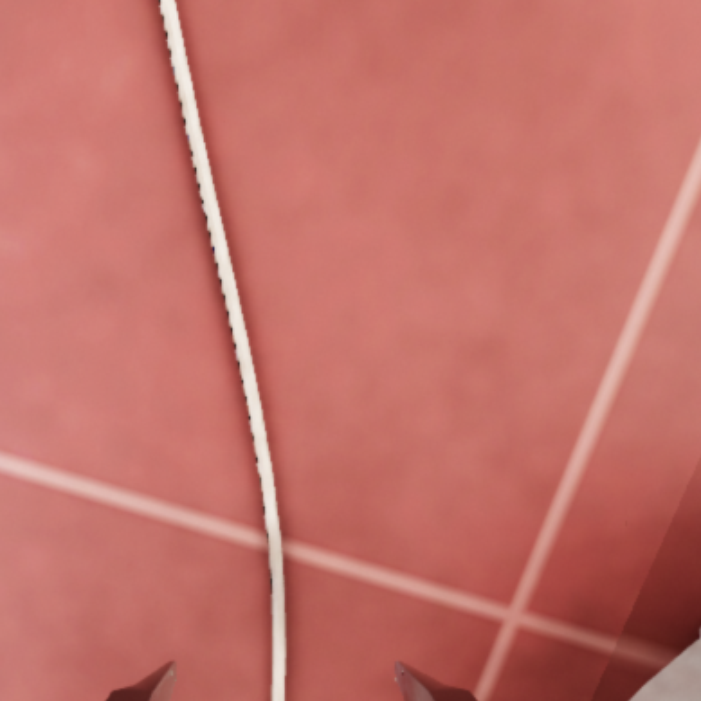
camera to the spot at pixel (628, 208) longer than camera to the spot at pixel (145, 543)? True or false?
true
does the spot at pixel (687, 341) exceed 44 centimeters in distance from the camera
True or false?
false
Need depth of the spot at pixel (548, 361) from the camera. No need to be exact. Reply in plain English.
About 23 centimeters.
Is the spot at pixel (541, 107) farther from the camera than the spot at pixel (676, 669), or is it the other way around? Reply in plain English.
The spot at pixel (541, 107) is deeper.
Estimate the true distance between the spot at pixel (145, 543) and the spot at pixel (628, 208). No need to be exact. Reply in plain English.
Roughly 28 centimeters in a straight line.
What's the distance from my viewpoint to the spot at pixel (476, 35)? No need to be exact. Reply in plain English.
About 24 centimeters.
